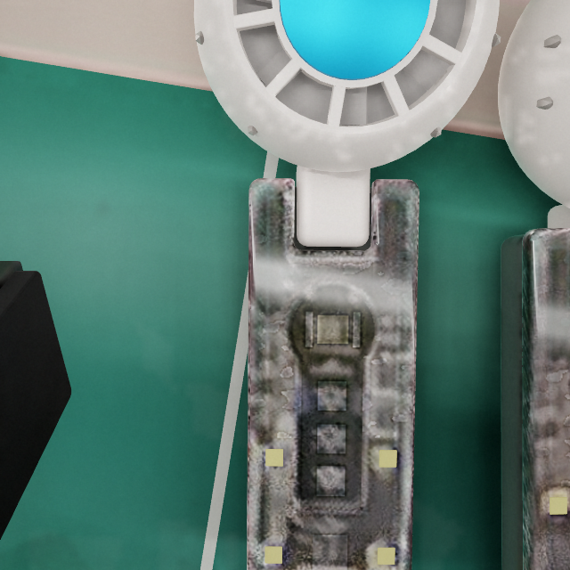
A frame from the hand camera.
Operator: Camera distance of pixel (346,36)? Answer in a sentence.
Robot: In this image, the depth of pixel (346,36) is roughly 9.9cm.
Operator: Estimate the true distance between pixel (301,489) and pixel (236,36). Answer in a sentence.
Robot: From pixel (301,489) to pixel (236,36) it is 10.7cm.
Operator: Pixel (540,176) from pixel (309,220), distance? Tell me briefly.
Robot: Straight-line distance, pixel (540,176) to pixel (309,220): 5.4cm.
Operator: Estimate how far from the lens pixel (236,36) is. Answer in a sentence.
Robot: Pixel (236,36) sits 10.0cm from the camera.
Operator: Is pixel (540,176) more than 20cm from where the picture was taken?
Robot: no
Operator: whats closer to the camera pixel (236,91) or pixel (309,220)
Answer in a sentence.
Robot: Of pixel (236,91) and pixel (309,220), the one in front from the camera's view is pixel (236,91).
